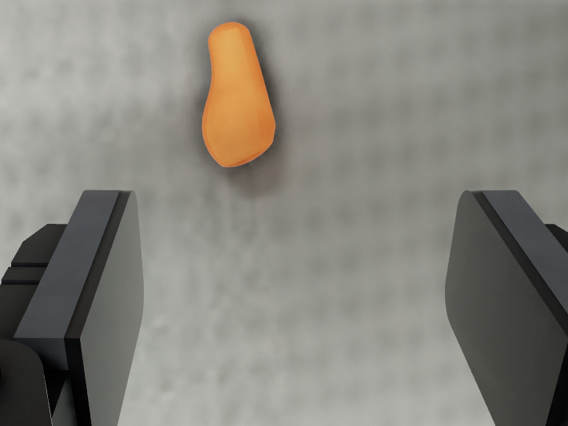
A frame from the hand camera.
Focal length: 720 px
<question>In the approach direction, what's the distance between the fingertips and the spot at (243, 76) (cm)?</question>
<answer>6.2</answer>
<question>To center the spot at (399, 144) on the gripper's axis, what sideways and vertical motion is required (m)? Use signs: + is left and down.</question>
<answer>(-0.029, 0.011)</answer>
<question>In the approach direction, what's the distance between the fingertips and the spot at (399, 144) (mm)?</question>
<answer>73</answer>
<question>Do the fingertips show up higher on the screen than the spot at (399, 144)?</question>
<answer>no</answer>
